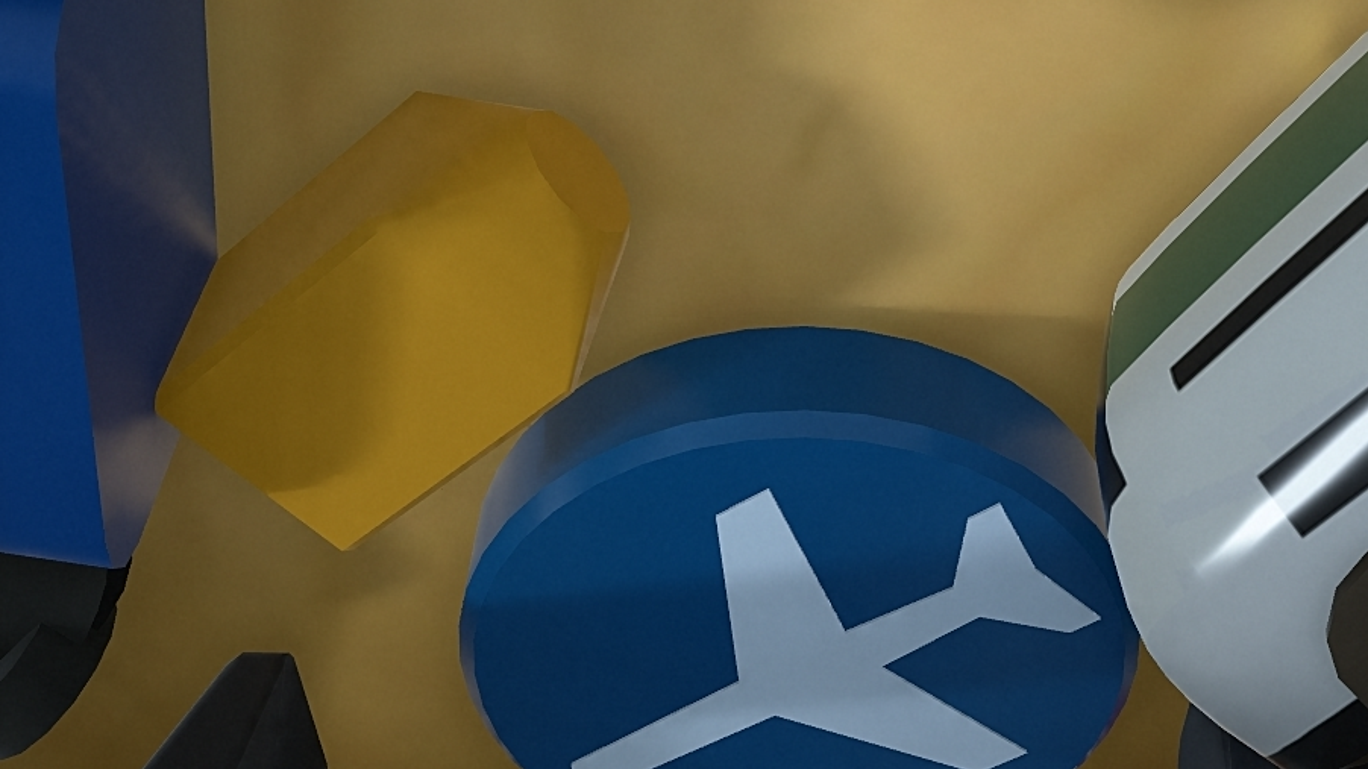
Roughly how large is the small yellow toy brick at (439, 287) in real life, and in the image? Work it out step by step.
Physical size ≈ 2.4 cm
Edges: (229, 467), (601, 150)
Size in pixels = √((601 − 229)² + (467 − 150)²) = 489 px
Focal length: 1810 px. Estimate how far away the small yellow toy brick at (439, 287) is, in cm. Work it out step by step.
Depth = focal length × physical size / size in pixels = 1810 × 2.4 / 489 = 8.9 cm
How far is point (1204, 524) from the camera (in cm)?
7.9
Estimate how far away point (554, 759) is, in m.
0.111
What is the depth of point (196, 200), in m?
0.091
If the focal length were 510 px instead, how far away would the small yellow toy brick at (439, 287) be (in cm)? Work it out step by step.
Depth = focal length × physical size / size in pixels = 510 × 2.4 / 489 = 2.5 cm
